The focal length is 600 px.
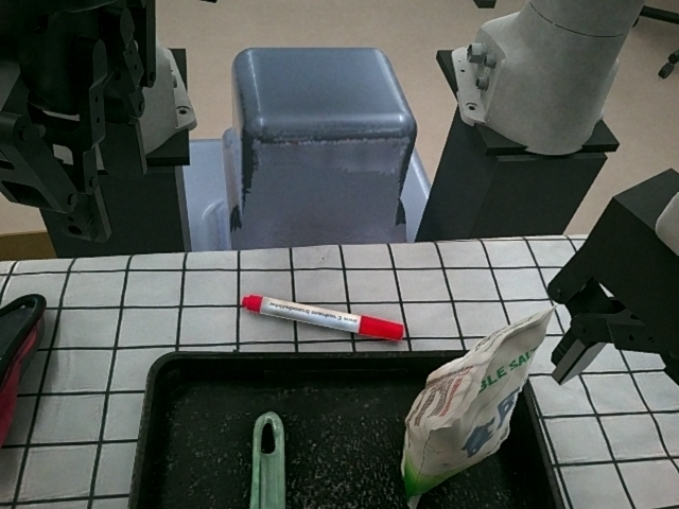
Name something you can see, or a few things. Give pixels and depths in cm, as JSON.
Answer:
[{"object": "white bag", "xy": [466, 421], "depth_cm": 33.1}, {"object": "green hand brush", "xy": [274, 484], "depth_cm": 40.0}]

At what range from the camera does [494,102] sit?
0.68m

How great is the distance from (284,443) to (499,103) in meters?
0.45

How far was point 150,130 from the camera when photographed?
0.60 meters

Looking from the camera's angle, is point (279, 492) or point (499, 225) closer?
point (279, 492)

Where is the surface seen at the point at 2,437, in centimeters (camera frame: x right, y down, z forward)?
(-22.9, 12.4, 40.6)

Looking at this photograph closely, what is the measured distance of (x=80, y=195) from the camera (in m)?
0.27

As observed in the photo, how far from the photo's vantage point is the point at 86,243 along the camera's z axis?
0.67 meters

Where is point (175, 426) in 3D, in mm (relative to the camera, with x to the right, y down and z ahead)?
(-119, 125, 433)

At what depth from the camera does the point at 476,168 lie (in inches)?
29.34

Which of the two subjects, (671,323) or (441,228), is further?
(441,228)

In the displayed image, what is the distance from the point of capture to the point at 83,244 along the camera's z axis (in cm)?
66.8

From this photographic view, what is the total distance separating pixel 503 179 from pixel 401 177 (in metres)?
0.12

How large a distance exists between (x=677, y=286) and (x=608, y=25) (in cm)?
53.2

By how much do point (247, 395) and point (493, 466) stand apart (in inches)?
7.52

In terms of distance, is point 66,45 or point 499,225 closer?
point 66,45

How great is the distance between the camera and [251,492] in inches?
15.73

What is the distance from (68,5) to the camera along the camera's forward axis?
201 mm
